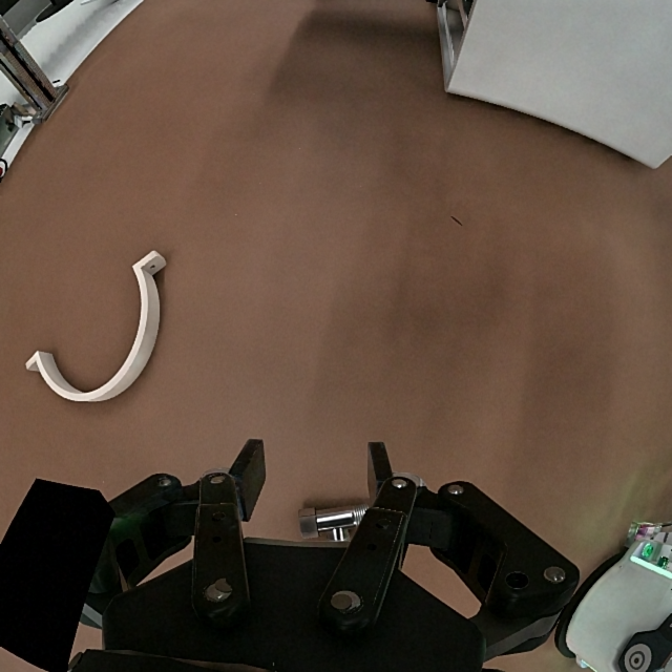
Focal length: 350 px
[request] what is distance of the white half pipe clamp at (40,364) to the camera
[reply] about 26.7 centimetres
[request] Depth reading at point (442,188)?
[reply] about 32.5 centimetres
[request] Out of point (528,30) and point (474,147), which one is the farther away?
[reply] point (474,147)
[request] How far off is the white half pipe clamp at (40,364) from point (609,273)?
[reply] about 63.6 centimetres
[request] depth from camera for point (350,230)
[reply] about 31.5 centimetres
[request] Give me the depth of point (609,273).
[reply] about 31.2 centimetres
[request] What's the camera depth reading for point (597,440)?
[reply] about 28.1 centimetres
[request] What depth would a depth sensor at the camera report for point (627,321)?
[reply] about 30.3 centimetres
